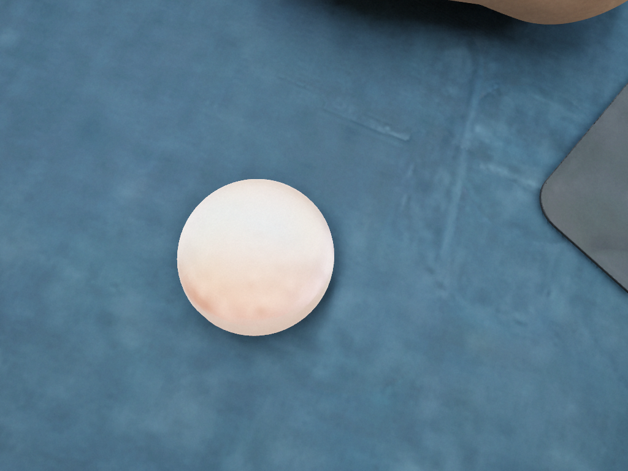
[INFO] proximity winner the spot at (412,465) vs the spot at (13,25): spot at (412,465)
[INFO] the spot at (491,271) depth (from camera) (centimeters): 20.8
[INFO] camera depth of the spot at (589,427) (centimeters): 19.4
[INFO] the spot at (526,356) camera distance (centimeters): 19.9
[INFO] the spot at (468,322) distance to camera (centimeters): 20.0
